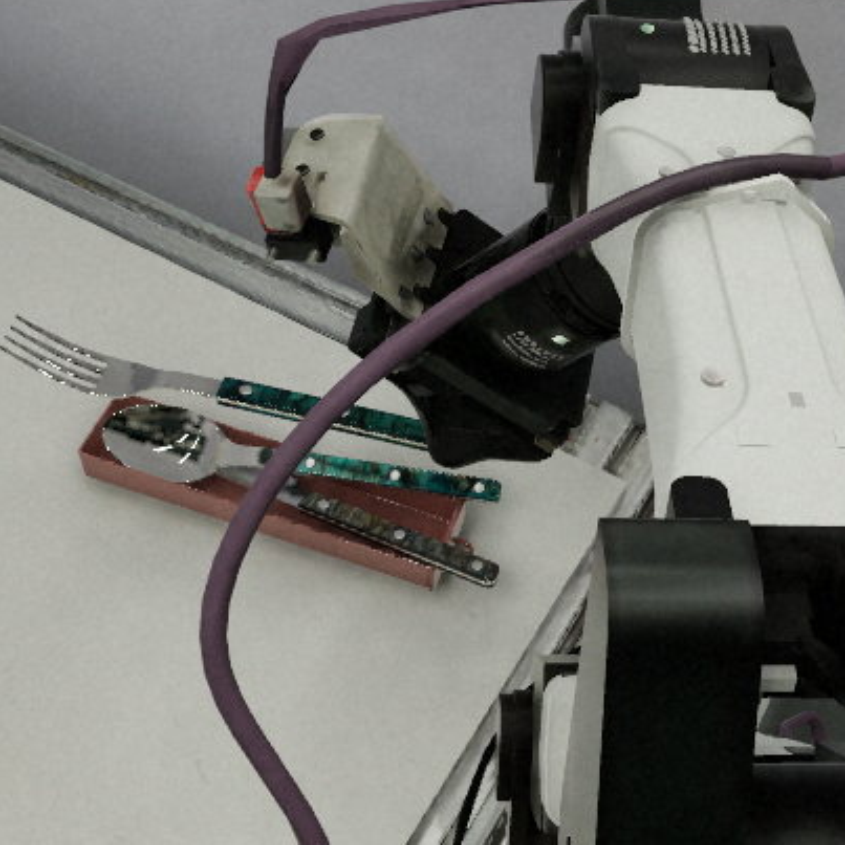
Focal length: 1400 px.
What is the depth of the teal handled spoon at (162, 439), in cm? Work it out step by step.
True size ≈ 7.3 cm
Edge pixels: (107, 421), (238, 465)
Size in pixels = √((238 - 107)² + (465 - 421)²) = 138 px
Depth = focal length × true size / size in pixels = 1400 × 7.3 / 138 = 74.1 cm
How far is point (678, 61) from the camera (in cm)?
42.7
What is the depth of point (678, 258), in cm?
34.5
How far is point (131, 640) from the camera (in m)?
0.710
